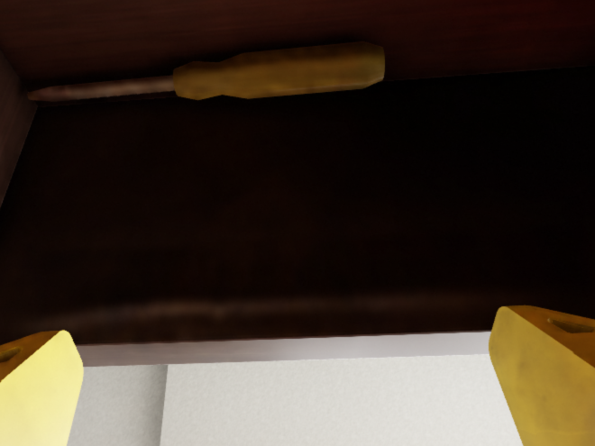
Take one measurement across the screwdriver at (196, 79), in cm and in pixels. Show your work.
Physical size ≈ 14.3 cm
Edges: (27, 94), (384, 63)
Size in pixels = √((384 - 27)² + (94 - 63)²) = 358 px
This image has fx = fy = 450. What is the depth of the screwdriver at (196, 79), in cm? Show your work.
Depth = focal length × physical size / size in pixels = 450 × 14.3 / 358 = 18.0 cm
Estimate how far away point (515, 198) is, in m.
0.155
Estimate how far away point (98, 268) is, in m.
0.155
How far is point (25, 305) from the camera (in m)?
0.150
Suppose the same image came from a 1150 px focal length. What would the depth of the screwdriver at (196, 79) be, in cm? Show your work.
Depth = focal length × physical size / size in pixels = 1150 × 14.3 / 358 = 45.9 cm
